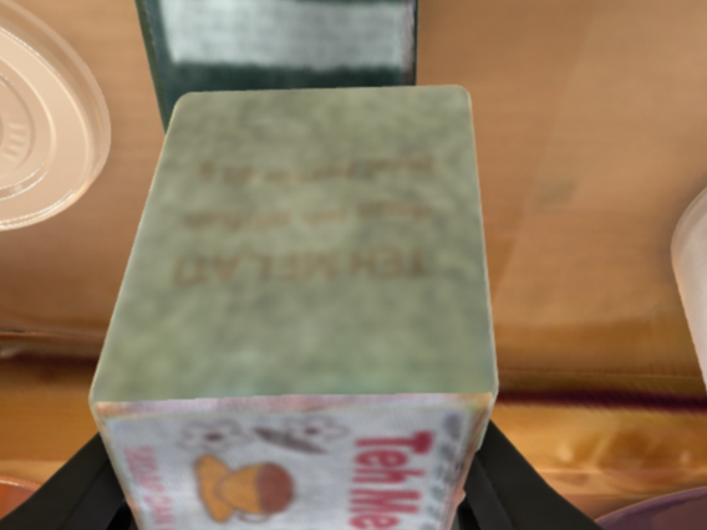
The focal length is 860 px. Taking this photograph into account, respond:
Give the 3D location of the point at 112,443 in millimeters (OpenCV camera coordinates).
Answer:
(-32, 24, 113)

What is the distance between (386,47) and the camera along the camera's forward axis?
15.6 centimetres

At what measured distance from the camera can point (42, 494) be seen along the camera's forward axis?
0.363 ft

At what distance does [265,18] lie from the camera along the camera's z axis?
0.15 meters

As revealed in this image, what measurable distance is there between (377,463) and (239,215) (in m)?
0.04

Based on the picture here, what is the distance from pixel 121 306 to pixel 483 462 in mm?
53

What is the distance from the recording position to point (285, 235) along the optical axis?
0.12 meters

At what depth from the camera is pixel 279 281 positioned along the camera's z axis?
4.57 inches

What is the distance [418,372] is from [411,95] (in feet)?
0.17

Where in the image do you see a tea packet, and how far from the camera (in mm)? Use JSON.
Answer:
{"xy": [222, 390], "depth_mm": 106}

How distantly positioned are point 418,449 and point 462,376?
0.052ft

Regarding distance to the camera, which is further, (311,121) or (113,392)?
(311,121)

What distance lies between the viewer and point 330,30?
0.15m

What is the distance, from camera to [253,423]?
0.360 feet

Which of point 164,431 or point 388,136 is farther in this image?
point 388,136

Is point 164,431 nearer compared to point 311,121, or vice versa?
point 164,431

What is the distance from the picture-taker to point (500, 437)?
0.404ft

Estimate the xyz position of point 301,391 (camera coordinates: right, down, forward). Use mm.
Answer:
(-6, 16, 106)
